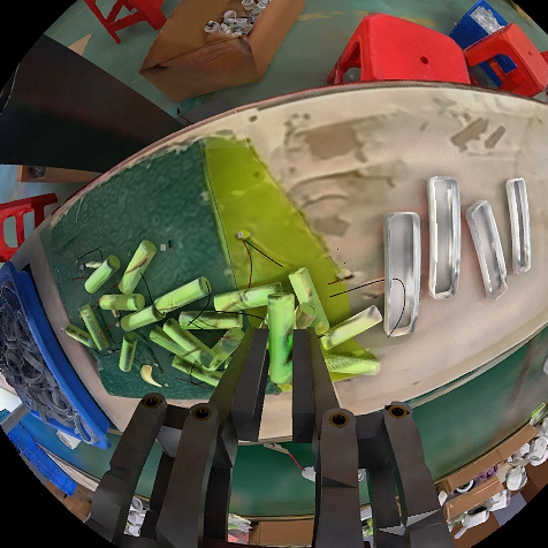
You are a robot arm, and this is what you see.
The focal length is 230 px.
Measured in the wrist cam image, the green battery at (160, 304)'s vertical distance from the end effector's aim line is 0.003 m up.
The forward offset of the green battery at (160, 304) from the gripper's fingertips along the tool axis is 0.042 m.
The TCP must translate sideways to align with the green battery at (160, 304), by 0.101 m left.
